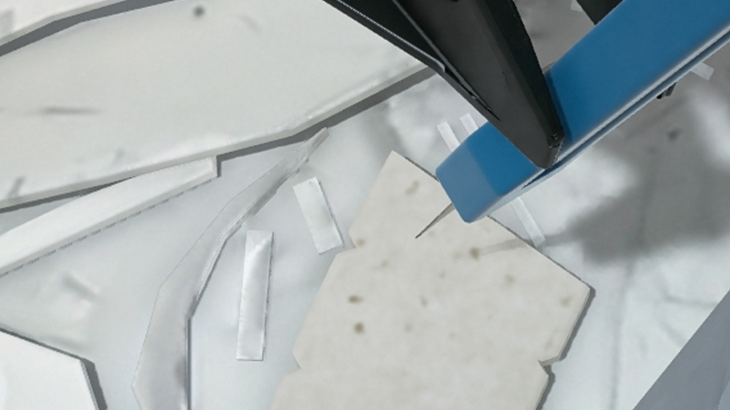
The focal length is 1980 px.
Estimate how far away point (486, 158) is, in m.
0.389
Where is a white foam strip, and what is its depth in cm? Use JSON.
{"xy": [71, 226], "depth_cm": 55.4}
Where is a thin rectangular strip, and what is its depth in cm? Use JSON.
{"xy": [248, 320], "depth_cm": 54.2}
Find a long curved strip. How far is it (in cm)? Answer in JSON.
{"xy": [160, 378], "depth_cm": 53.7}
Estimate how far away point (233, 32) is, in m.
0.562
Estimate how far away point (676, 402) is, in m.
0.131
